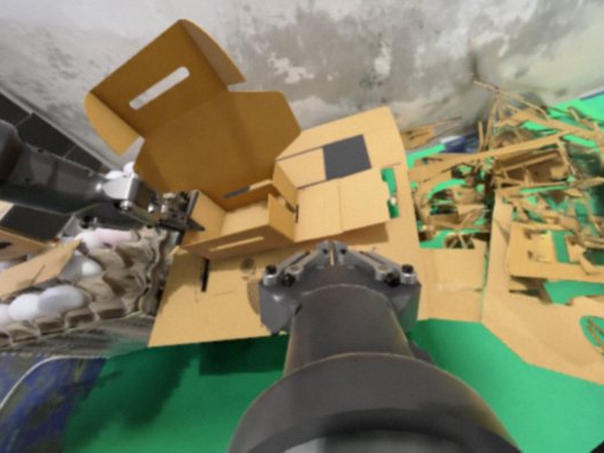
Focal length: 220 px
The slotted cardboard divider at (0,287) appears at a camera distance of 35.4 cm.
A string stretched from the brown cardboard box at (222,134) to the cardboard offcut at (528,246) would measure 42.7 cm.
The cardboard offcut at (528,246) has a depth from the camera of 27.0 cm.
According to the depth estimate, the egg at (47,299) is 32.0 cm from the camera.
